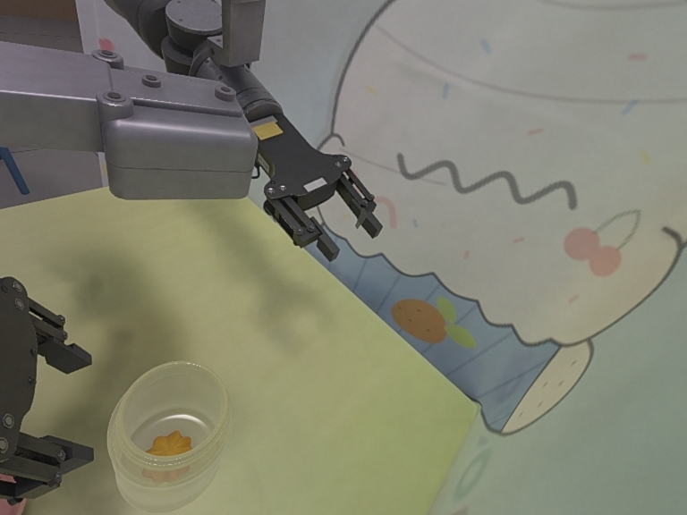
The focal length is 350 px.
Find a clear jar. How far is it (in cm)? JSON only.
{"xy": [187, 400], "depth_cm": 32.6}
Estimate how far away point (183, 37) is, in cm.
33.4
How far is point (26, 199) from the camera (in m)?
1.329
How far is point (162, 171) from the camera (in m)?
0.103
